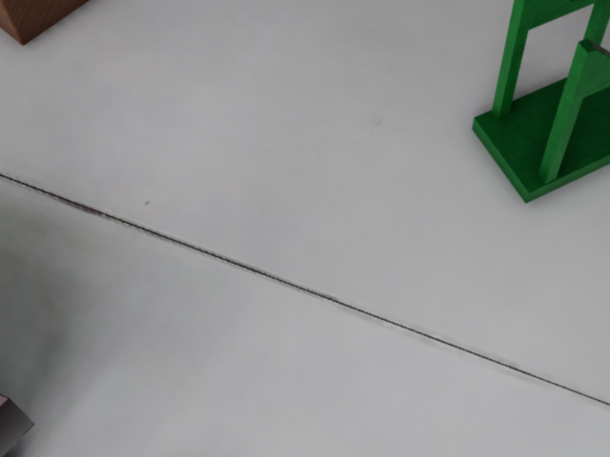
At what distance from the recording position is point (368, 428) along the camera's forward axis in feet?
1.53

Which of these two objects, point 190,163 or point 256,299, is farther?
point 190,163

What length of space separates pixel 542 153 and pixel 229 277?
0.20m

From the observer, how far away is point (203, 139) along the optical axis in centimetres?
56.3

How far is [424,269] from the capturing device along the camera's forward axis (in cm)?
50.9

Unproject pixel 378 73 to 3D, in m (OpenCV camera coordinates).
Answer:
(0.048, -0.100, 0.582)

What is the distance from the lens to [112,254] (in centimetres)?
52.6

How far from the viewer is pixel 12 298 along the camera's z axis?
515 millimetres

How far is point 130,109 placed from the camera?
1.894 feet

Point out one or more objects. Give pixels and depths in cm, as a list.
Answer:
- cradle [556, 136]: 48.3 cm

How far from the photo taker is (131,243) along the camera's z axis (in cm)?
52.9

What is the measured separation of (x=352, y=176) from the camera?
0.54 m

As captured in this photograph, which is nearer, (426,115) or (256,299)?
(256,299)

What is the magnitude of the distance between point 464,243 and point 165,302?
0.17 meters

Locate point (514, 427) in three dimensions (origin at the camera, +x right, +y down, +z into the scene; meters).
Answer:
(0.109, 0.103, 0.460)

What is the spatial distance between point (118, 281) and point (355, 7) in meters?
0.24

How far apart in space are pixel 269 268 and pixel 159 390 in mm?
89
